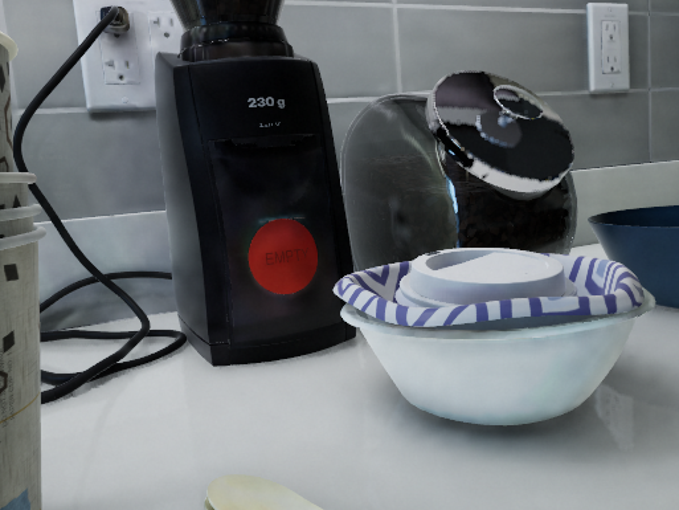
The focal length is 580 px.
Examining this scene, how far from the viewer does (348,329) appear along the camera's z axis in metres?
0.43

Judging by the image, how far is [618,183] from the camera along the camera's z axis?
2.618ft

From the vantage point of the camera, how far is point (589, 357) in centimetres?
25.5

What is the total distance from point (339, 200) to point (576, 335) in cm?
21.3

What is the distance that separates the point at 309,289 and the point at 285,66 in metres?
0.16

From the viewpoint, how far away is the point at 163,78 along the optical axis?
415 mm

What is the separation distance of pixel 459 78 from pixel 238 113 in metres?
0.21

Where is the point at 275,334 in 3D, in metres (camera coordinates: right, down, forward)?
(-0.043, 0.054, 0.389)

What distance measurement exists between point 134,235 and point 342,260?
0.24 m

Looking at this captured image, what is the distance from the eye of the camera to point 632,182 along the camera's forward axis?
80.8 centimetres

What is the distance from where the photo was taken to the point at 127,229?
1.783 ft

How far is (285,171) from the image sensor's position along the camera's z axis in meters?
0.40

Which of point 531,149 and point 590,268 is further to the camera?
point 531,149

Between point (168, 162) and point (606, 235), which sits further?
point (606, 235)

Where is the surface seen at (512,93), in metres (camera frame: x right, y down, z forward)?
(0.137, -0.128, 0.462)

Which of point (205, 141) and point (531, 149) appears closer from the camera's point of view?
point (205, 141)

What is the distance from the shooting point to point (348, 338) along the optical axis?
42.8cm
